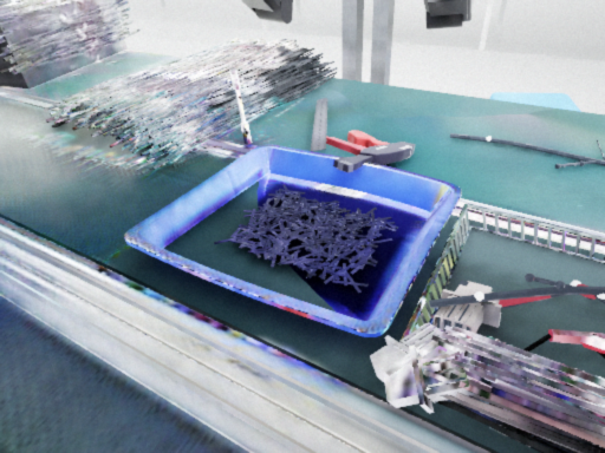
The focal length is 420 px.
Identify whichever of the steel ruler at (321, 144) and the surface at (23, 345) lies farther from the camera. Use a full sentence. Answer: Of the steel ruler at (321, 144) and the surface at (23, 345), the more remote from the camera is the steel ruler at (321, 144).
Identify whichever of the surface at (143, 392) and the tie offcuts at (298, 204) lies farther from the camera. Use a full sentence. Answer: Of the surface at (143, 392) and the tie offcuts at (298, 204), the more remote from the camera is the tie offcuts at (298, 204).
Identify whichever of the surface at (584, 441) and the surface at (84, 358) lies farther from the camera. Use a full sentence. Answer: Of the surface at (584, 441) and the surface at (84, 358), the more remote from the camera is the surface at (84, 358).
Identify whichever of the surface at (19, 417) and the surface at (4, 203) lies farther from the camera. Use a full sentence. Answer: Of the surface at (19, 417) and the surface at (4, 203), the more remote from the camera is the surface at (4, 203).
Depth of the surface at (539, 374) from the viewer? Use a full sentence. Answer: The range from the camera to the surface at (539, 374) is 32.3 cm.
